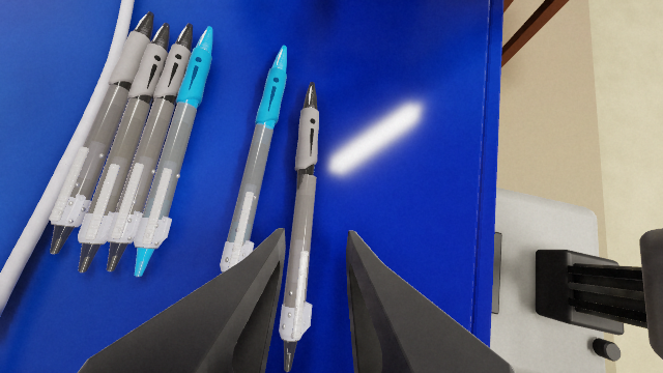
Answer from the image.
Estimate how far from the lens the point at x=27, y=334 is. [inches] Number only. 4.5
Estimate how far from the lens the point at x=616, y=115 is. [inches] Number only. 39.1
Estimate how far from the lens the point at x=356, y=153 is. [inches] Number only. 5.6
